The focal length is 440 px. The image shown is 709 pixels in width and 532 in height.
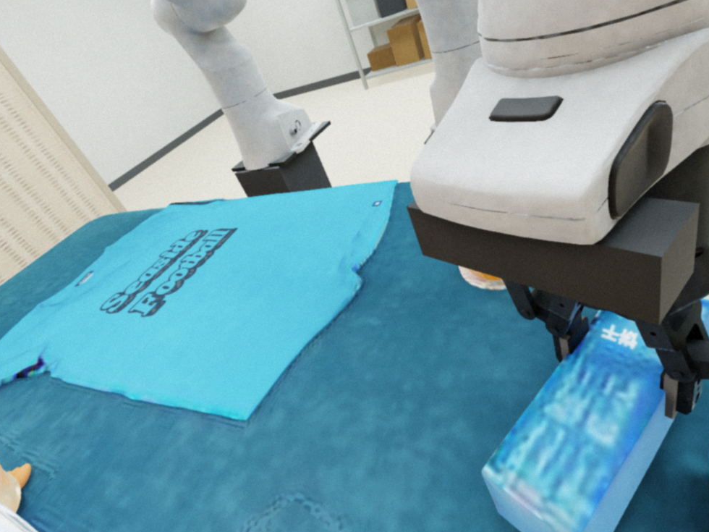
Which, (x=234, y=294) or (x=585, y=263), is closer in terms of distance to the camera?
(x=585, y=263)

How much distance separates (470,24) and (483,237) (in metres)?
0.583

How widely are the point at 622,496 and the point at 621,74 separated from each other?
210 mm

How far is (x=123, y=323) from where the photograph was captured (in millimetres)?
638

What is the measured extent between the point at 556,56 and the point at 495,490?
0.207 metres

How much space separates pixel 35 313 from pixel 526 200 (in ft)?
2.959

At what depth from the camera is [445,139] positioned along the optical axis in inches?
5.91

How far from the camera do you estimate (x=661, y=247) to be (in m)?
0.114

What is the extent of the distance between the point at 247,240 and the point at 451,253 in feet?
1.886

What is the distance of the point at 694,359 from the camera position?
8.35 inches

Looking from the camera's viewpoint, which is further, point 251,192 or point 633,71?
point 251,192

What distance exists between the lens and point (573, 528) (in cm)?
19.9

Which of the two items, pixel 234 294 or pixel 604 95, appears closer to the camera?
pixel 604 95

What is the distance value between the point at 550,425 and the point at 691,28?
192 millimetres

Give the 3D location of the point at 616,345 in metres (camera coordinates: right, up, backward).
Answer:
(0.155, -0.047, -0.263)

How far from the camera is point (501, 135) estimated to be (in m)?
0.135

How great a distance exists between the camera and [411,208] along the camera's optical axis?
176 millimetres

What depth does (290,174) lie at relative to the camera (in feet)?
3.251

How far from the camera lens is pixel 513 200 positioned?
123 mm

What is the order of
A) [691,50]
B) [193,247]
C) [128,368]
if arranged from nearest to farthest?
[691,50], [128,368], [193,247]

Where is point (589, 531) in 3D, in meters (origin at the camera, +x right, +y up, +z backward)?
(0.108, -0.122, -0.204)

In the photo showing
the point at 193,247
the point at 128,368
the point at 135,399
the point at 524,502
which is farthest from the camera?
the point at 193,247

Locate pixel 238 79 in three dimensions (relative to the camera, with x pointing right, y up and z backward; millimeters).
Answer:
(-236, 377, -895)
